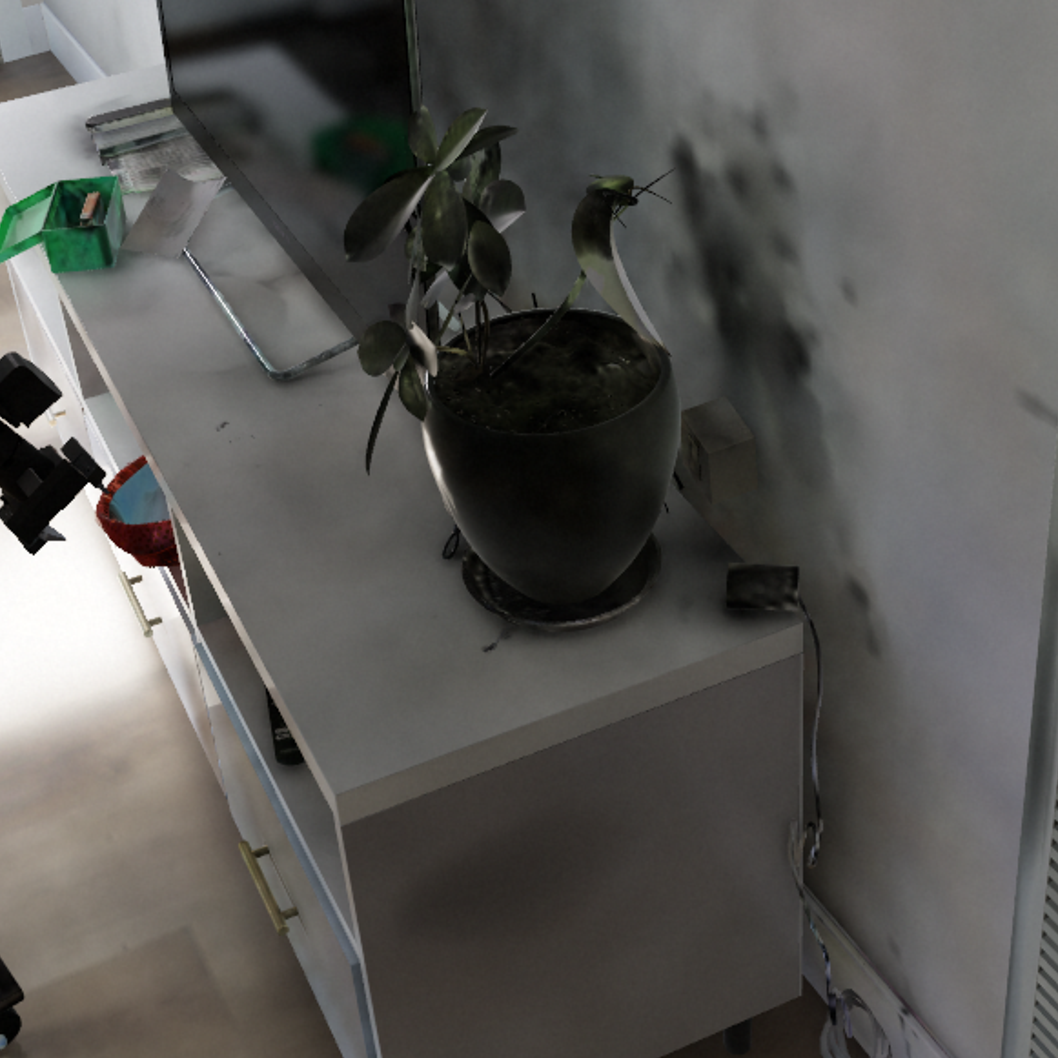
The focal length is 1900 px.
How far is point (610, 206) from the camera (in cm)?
164.5
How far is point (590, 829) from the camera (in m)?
1.73
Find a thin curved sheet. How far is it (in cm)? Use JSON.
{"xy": [177, 193], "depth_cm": 251.9}
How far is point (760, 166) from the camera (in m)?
1.69
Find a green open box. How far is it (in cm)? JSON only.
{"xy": [75, 241], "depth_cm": 238.3}
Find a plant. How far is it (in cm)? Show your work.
Location: (501, 396)
Edge pixels: (360, 364), (662, 342)
Apparent size = sqrt((662 - 360)**2 + (364 - 342)**2) = 303 px
Real size ~ 26.5 cm
Distance from the camera = focal length * real size / apparent size = 1900 * 26.5 / 303 = 166.2 cm
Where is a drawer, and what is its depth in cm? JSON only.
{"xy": [281, 865], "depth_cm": 196.6}
